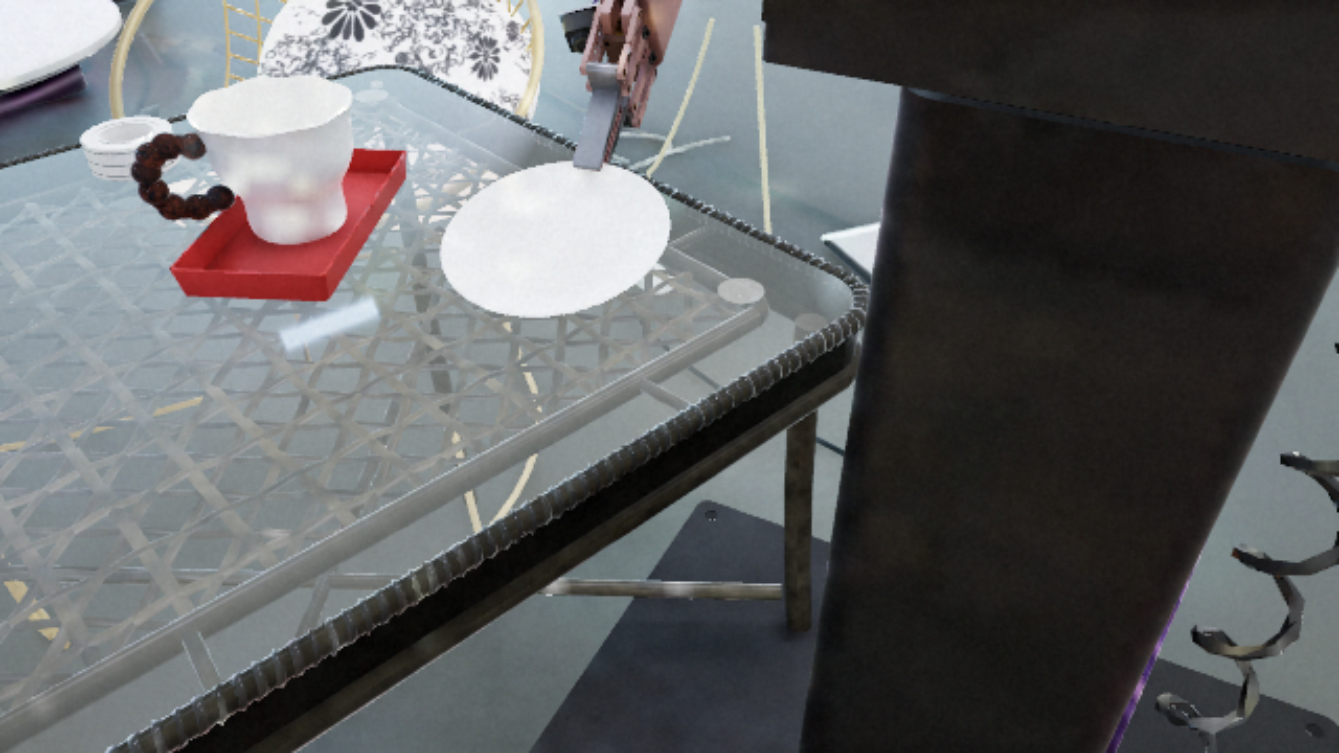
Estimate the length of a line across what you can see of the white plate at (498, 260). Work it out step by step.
Actual size ≈ 15.2 cm
Opposite edges: (443, 238), (667, 238)
Apparent size = 667 − 443 = 224 px
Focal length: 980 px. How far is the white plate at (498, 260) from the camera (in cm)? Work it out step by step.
Depth = focal length × actual size / apparent size = 980 × 15.2 / 224 = 66.5 cm
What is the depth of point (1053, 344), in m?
0.338
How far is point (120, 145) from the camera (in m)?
0.782
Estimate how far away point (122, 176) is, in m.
0.791
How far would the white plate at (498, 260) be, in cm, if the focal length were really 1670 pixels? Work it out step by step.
Depth = focal length × actual size / apparent size = 1670 × 15.2 / 224 = 113.3 cm
